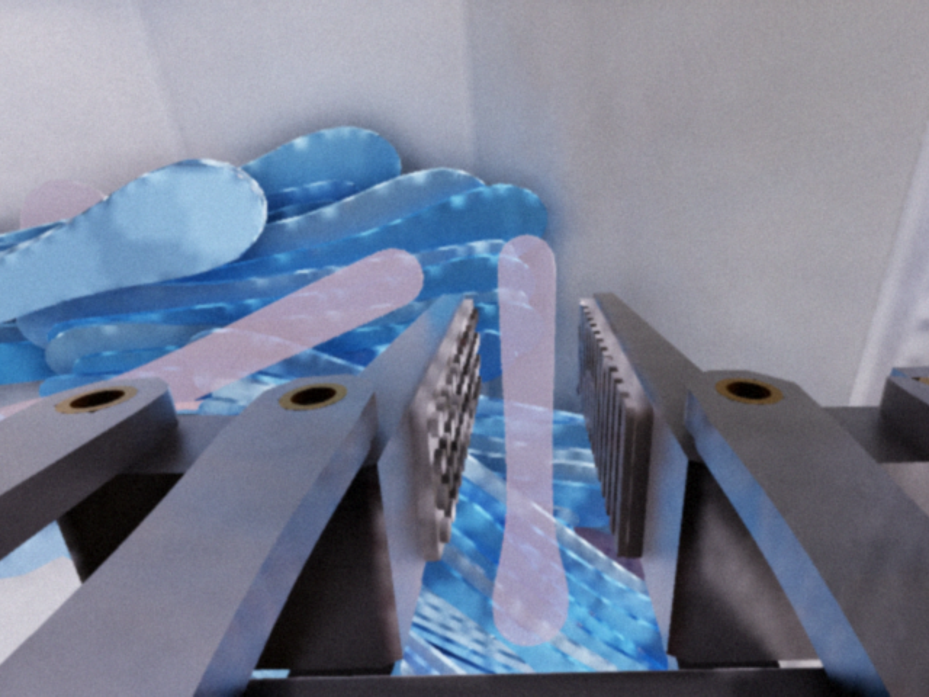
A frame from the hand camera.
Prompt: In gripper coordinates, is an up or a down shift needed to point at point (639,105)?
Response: For pointing at point (639,105), the required vertical shift in the gripper's own frame is up.

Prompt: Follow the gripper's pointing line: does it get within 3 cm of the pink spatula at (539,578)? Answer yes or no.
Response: no

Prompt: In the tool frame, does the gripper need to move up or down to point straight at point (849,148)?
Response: For pointing at point (849,148), the required vertical shift in the gripper's own frame is up.

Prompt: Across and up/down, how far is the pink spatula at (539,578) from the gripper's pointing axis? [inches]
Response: The alignment correction needed for the pink spatula at (539,578) in the gripper's own frame is 0.1 in right and 2.8 in down.

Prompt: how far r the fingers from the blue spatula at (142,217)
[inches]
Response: Right now, the blue spatula at (142,217) is 3.5 in from the gripper tips.

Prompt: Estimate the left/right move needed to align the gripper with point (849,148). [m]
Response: Taken left-right from the claw, point (849,148) is located 0.068 m right.

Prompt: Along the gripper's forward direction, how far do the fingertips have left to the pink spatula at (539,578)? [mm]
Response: Ignoring sideways offset, the pink spatula at (539,578) is ahead of the fingertips along the approach axis by 8 mm.

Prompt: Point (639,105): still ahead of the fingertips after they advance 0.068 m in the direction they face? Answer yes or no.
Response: no

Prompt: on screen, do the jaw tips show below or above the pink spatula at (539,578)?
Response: The jaw tips appear above the pink spatula at (539,578) in the photo.

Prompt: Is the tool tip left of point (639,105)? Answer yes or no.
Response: yes

